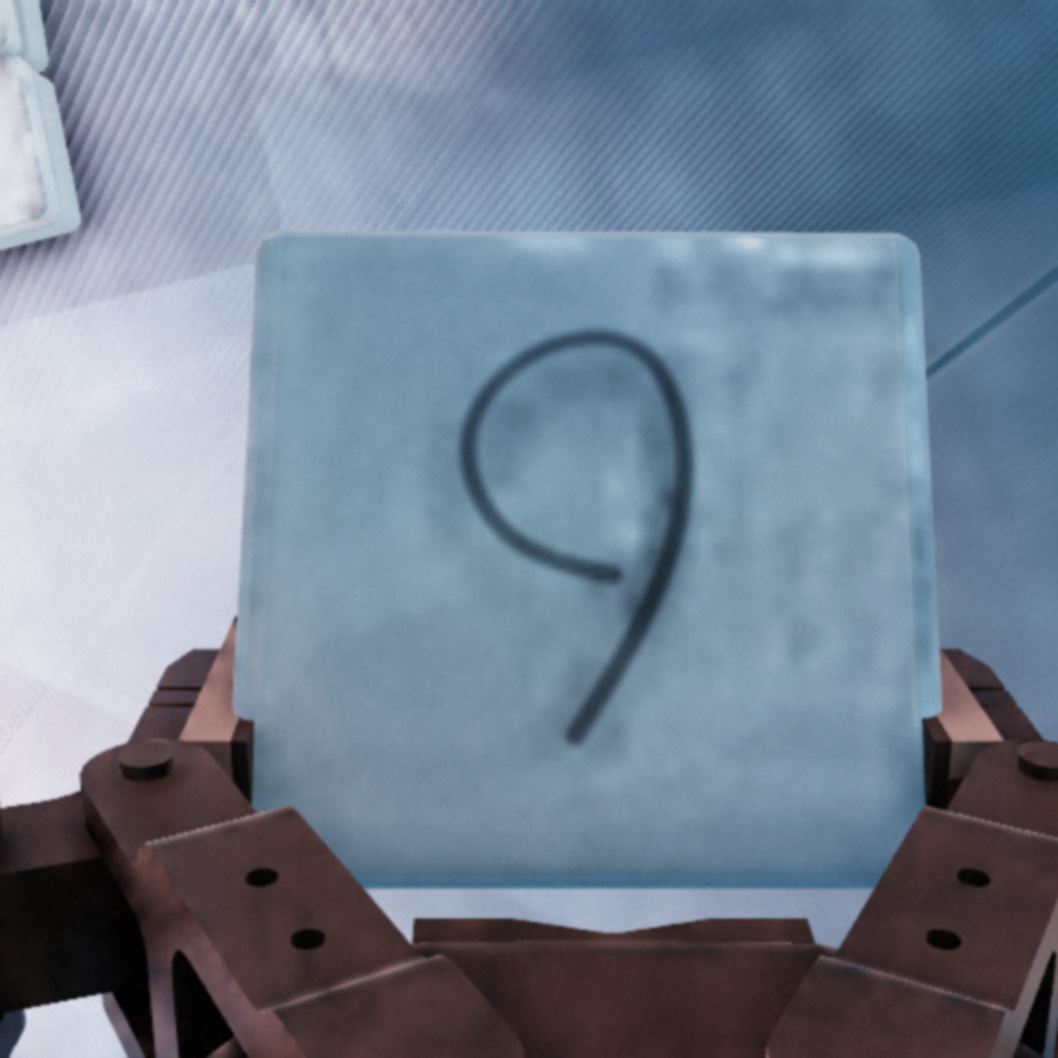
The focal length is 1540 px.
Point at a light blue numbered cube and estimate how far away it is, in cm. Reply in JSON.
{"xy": [724, 636], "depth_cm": 15.4}
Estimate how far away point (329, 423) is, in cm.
15.6
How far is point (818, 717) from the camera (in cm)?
15.3
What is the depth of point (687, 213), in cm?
26.5
